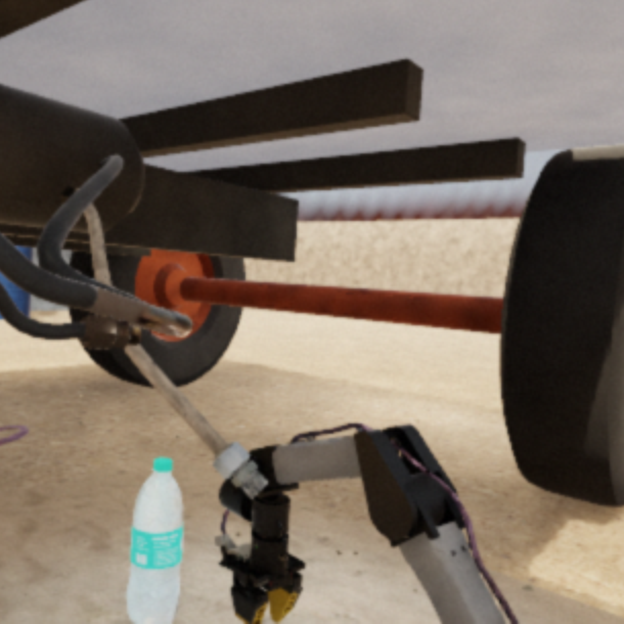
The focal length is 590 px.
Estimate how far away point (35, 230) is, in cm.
133.7
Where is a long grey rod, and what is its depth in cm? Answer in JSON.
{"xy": [193, 422], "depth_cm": 52.9}
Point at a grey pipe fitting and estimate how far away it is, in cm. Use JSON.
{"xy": [250, 485], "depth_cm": 50.7}
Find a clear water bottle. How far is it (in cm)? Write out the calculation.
Position in the image: (158, 571)
Edges: (131, 545), (182, 548)
Size in the image = √((182 − 131)² + (548 − 545)²) = 51 px
Real size ≈ 8.1 cm
Distance = focal length × real size ÷ size in the image = 590 × 8.1 ÷ 51 = 93.7 cm
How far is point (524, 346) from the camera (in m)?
1.400
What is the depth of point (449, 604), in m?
0.633
